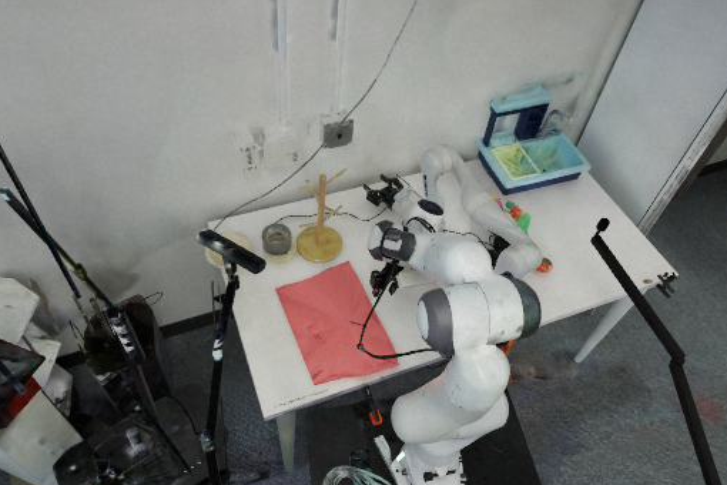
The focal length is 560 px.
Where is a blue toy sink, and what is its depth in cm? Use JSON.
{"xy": [548, 157], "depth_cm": 240.2}
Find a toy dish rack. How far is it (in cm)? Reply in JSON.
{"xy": [511, 151], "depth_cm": 229.9}
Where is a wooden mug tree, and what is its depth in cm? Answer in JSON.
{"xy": [318, 247], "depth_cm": 199.0}
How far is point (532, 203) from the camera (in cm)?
223.3
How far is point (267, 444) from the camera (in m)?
2.272
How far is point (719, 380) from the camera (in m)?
2.623
